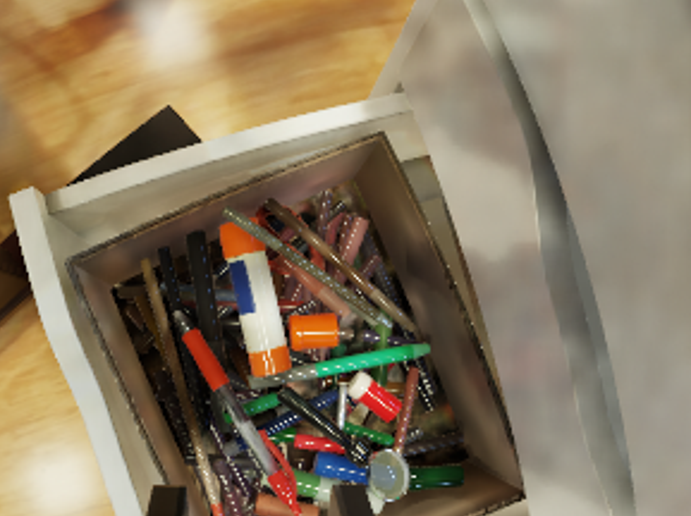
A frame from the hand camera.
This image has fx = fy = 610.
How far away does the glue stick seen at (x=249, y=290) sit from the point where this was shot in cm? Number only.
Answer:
34.8
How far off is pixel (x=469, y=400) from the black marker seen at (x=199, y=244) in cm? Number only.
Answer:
19.5
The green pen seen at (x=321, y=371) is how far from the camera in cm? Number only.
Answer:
36.8
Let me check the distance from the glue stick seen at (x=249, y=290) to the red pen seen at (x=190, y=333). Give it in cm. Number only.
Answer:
4.4
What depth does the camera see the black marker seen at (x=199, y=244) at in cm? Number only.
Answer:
36.2
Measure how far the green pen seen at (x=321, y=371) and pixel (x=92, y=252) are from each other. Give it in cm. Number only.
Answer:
15.5
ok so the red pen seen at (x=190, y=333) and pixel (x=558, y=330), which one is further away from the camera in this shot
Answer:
red pen seen at (x=190, y=333)
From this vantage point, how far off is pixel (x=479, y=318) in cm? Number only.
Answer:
46.3
